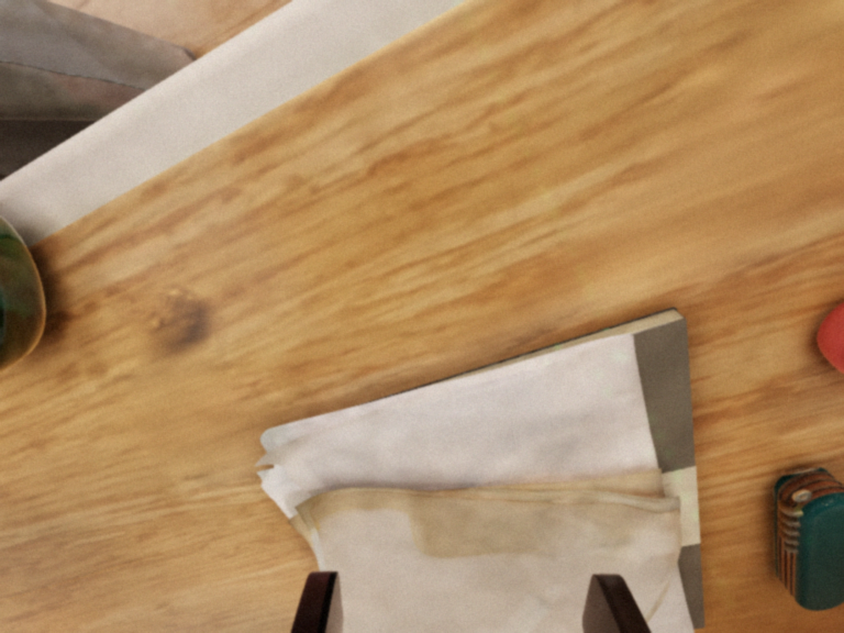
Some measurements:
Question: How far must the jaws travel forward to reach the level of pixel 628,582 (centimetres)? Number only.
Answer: 4.7

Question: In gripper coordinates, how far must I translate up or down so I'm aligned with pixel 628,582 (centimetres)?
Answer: 7.6 down

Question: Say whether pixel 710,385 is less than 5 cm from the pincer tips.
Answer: No

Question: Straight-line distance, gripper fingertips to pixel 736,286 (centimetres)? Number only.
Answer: 11.4

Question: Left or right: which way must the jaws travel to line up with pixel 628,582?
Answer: right

